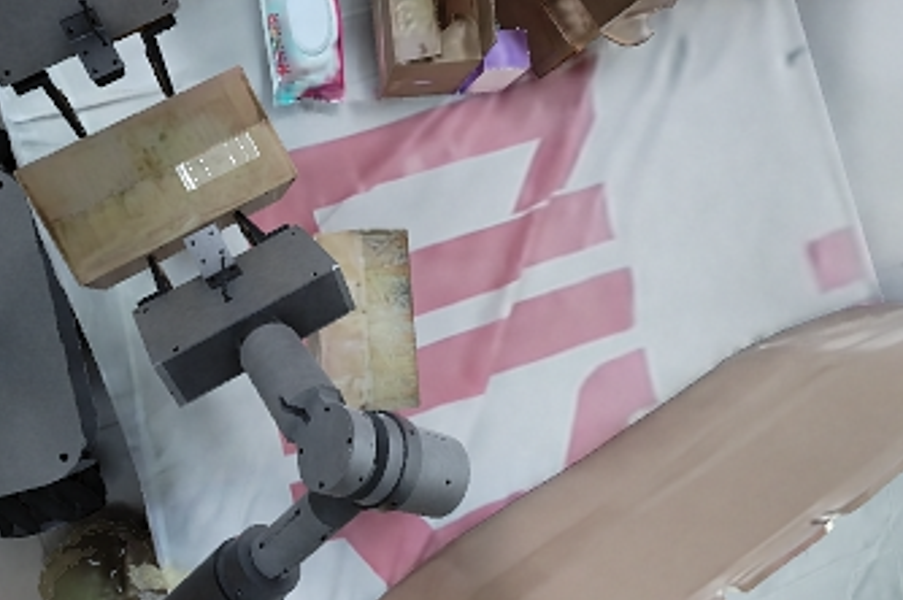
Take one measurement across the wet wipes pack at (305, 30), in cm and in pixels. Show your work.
Actual size ≈ 9.7 cm
Edges: (265, 35), (343, 26)
Apparent size = √((343 - 265)² + (35 - 26)²) = 79 px
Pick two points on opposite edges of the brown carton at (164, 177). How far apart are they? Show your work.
Actual size ≈ 20.9 cm
Edges: (49, 235), (271, 124)
Apparent size = √((271 - 49)² + (235 - 124)²) = 248 px
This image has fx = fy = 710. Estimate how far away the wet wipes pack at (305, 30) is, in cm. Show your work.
Depth = focal length · actual size / apparent size = 710 · 9.7 / 79 = 87.2 cm
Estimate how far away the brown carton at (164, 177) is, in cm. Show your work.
Depth = focal length · actual size / apparent size = 710 · 20.9 / 248 = 59.8 cm
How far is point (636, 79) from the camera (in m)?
1.056
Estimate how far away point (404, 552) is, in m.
0.972
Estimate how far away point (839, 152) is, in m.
1.129
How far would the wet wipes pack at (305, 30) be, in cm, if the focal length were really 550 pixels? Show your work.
Depth = focal length · actual size / apparent size = 550 · 9.7 / 79 = 67.5 cm
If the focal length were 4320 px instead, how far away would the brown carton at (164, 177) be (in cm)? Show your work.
Depth = focal length · actual size / apparent size = 4320 · 20.9 / 248 = 364.1 cm
